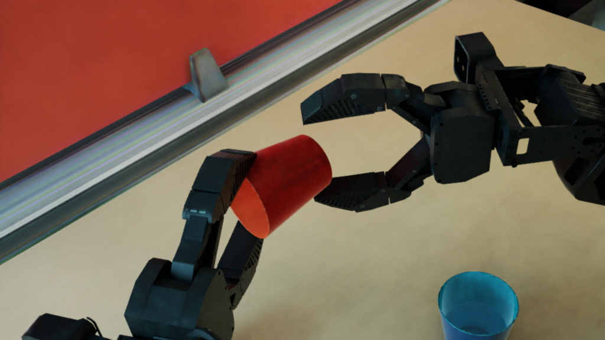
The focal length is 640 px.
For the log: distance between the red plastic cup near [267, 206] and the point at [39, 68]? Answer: 0.449 m
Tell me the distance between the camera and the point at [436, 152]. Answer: 0.588 m
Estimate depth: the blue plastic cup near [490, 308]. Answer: 0.672 m
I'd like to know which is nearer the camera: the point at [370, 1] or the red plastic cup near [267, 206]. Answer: The red plastic cup near [267, 206]
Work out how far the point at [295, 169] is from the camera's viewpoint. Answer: 0.564 m
